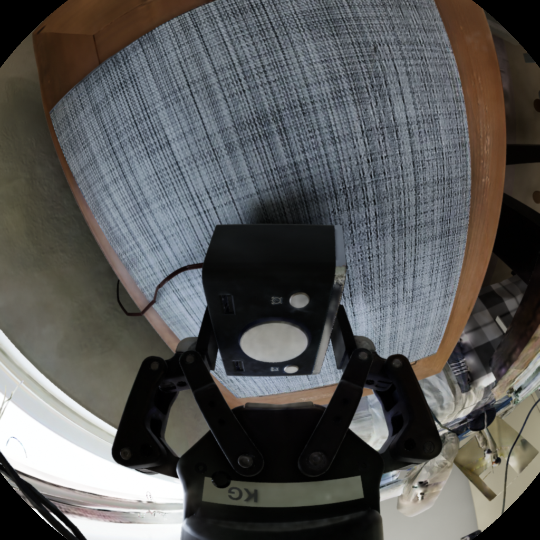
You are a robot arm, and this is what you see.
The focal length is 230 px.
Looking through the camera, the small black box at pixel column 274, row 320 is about 12.0 centimeters away.
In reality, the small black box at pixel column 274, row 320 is 6.8 centimeters wide.
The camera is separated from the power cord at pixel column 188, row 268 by 17.3 centimeters.
